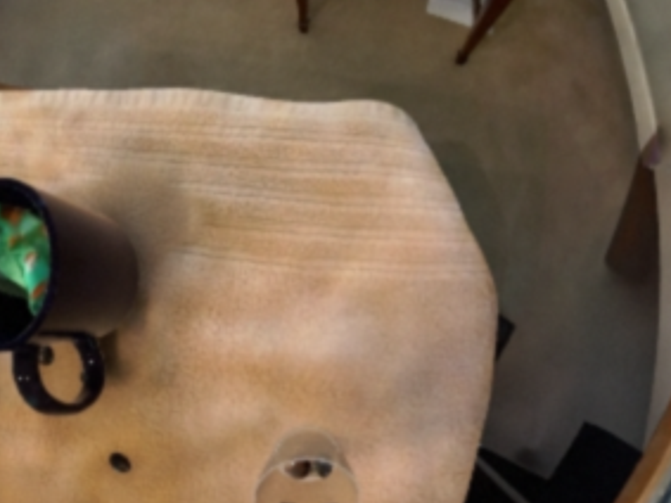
### How far into the scene is the spot at pixel (501,79), counting from the camera? Tell me briefly.
Looks like 111.5 cm.

### Let me know the depth of the black mug at (93,302). Answer in a sentence.
Its depth is about 18.6 cm.

### Out of the spot at pixel (638,141) and the spot at pixel (259,181), which one is the farther away? Answer in a sentence.
The spot at pixel (638,141) is deeper.

### Is the spot at pixel (546,250) or the spot at pixel (432,233) the nearer one? Answer in a sentence.
The spot at pixel (432,233) is closest.

### How much farther into the scene does the spot at pixel (506,186) lie than the spot at pixel (278,179)? Tell me briefly.
Roughly 83.5 cm.

### How much is the distance from the black mug at (93,302) to the spot at pixel (546,250)? Tell me briefly.
About 114.0 cm, straight-line.

